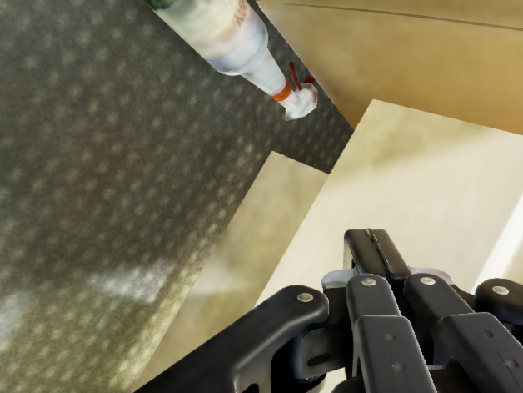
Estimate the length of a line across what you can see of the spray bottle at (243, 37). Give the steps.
True span ≈ 8.3 cm
Edges: (214, 68), (261, 19)
Span in pixels = √((261 - 214)² + (68 - 19)²) = 68 px
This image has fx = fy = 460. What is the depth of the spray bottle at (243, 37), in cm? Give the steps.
Distance = focal length × true span / span in pixels = 460 × 8.3 / 68 = 56.1 cm
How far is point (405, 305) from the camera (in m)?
0.13
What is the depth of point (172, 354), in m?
0.59
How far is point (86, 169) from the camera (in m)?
0.55
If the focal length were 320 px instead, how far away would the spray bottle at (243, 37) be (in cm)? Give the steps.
Distance = focal length × true span / span in pixels = 320 × 8.3 / 68 = 39.1 cm
